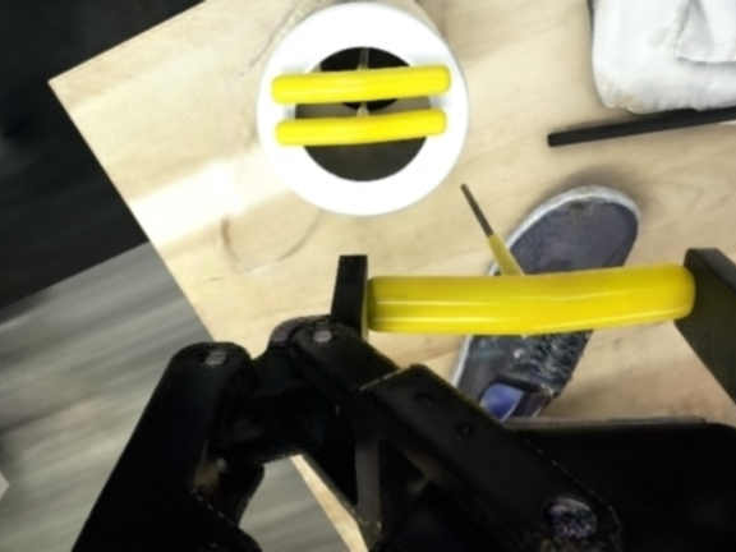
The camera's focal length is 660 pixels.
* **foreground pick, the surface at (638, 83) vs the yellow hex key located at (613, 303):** The yellow hex key located at (613, 303)
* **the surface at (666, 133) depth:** 46.4 centimeters
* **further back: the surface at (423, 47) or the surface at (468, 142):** The surface at (468, 142)
